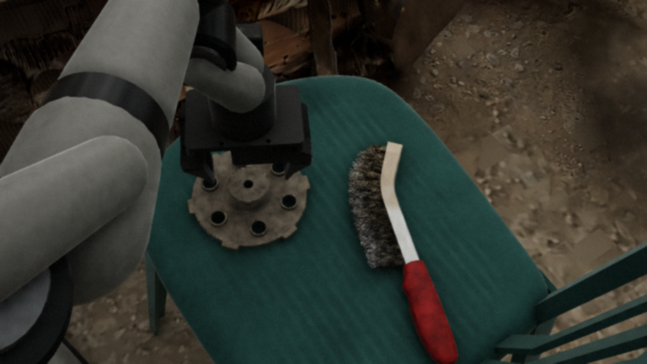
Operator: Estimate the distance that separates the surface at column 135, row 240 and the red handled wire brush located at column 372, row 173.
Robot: Approximately 45.2 cm.
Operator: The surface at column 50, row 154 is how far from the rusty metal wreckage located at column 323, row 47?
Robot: Approximately 79.4 cm.
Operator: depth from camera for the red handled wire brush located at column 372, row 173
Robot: Approximately 71.4 cm.
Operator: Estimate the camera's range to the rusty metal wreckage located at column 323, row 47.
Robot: Approximately 103.5 cm.
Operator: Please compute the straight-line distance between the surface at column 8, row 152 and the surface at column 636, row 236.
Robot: Approximately 110.7 cm.
